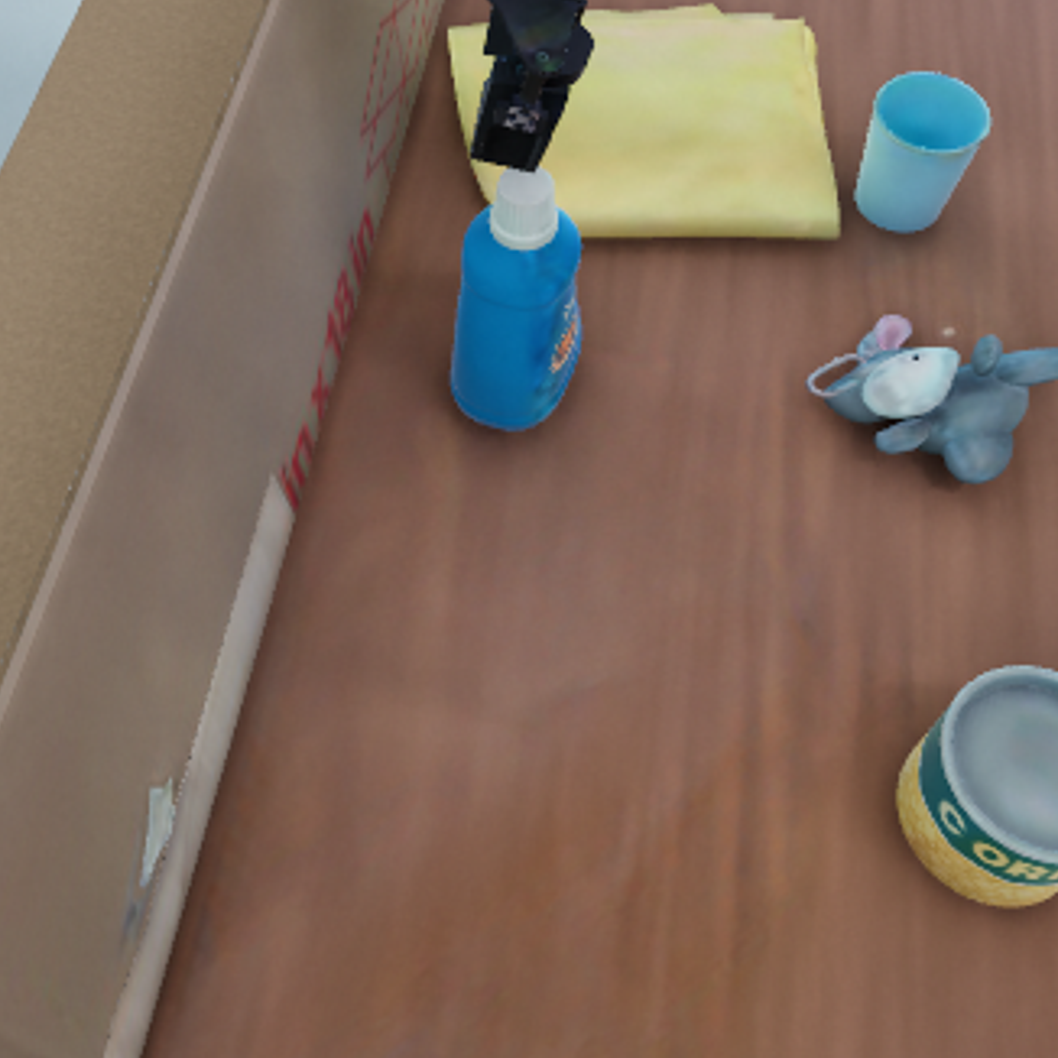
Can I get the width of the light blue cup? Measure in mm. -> About 46 mm.
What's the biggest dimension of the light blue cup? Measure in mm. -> About 73 mm.
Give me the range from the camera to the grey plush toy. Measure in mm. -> About 560 mm.
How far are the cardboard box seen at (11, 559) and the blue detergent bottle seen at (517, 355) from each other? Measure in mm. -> About 234 mm.
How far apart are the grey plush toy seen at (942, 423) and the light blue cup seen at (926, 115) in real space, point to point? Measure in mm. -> About 162 mm.
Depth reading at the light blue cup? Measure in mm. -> About 635 mm.
